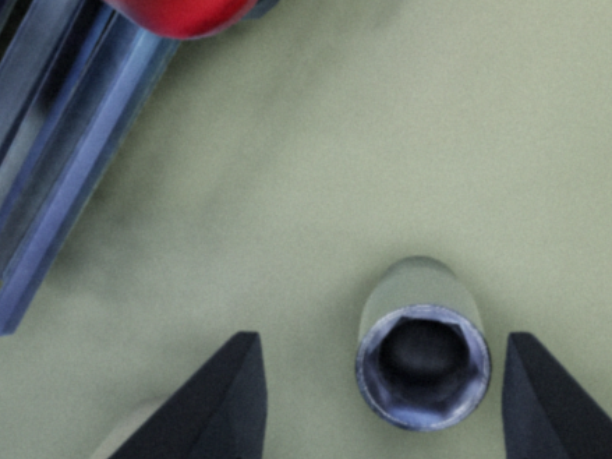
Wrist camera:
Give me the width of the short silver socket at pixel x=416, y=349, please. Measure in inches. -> Approximately 0.6 in.
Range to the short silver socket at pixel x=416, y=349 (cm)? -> Approximately 9.4 cm.
